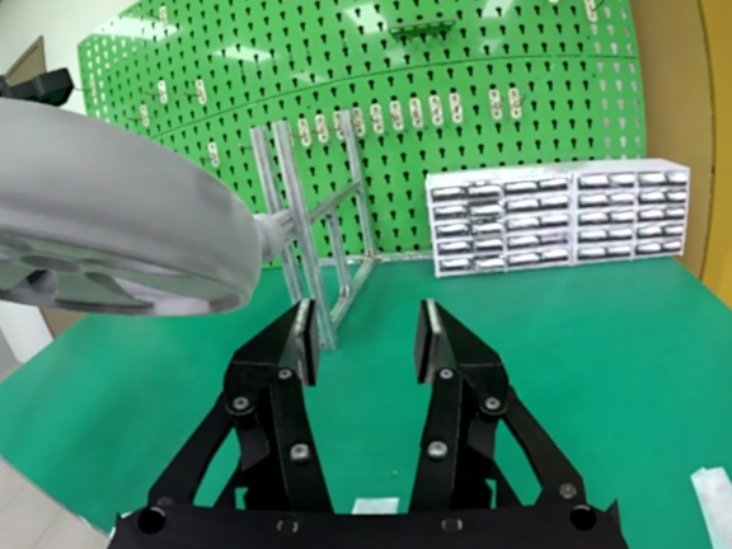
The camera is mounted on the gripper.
- Which is closer: the gray wheel at pixel (116, 187), the spot at pixel (516, 200)?
- The gray wheel at pixel (116, 187).
- Which one is farther, camera-wise: the stand at pixel (280, 239) or the spot at pixel (586, 23)?
- The spot at pixel (586, 23).
- If I'm looking through this camera, how far away is the spot at pixel (355, 101) in m? Round it.
- Roughly 0.87 m.
- How far is the spot at pixel (263, 186) from where the picture was taken in m? Round it.
- Roughly 0.55 m.
- Let me know whether the spot at pixel (184, 172) is farther from the camera than 0.063 m. Reply YES or NO.
- YES.
- How far does the camera sit from the spot at pixel (305, 228) in m? Round it.
- Roughly 0.57 m.
- Length of the straight line joining the stand at pixel (280, 239) and the gray wheel at pixel (116, 187) in m? Round it.
- Roughly 0.39 m.
